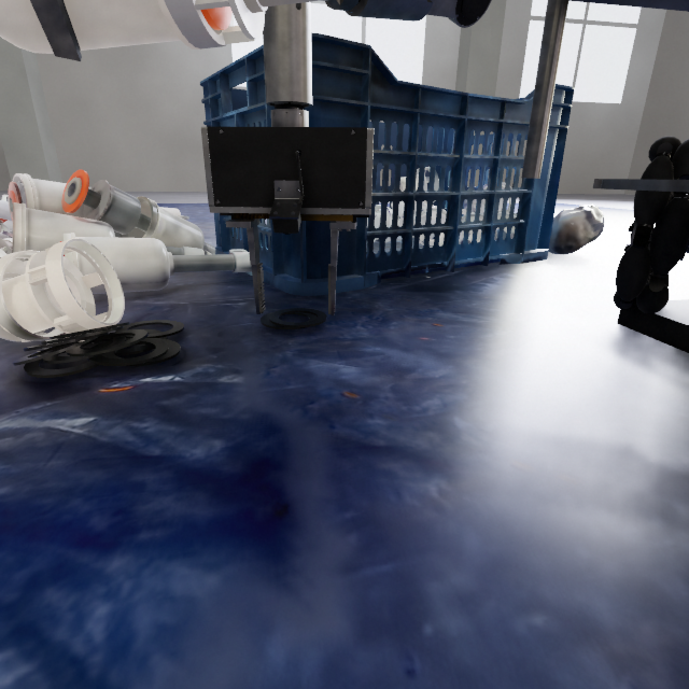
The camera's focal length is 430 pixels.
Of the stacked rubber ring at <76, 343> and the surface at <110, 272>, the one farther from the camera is the surface at <110, 272>.
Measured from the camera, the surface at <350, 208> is 42.3 centimeters away.
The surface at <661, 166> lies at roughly 38.3 centimeters from the camera.
